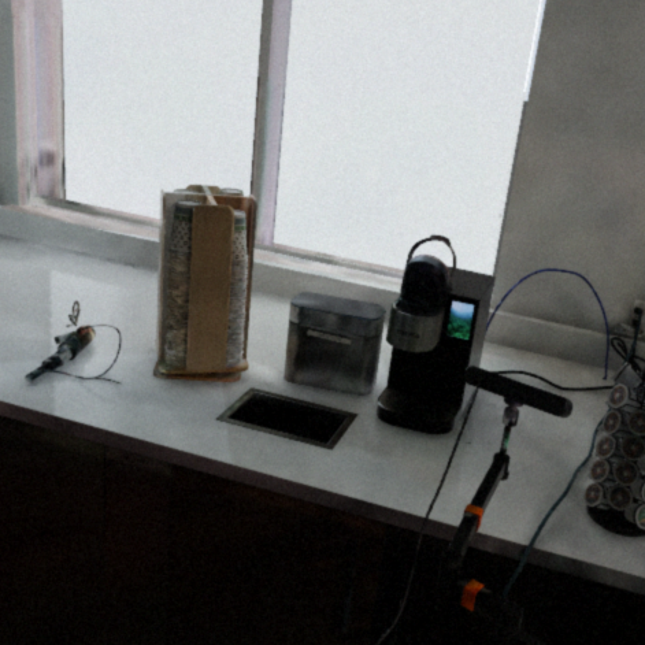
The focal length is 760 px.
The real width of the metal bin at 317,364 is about 0.8 ft.
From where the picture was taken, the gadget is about 6.5 ft away.
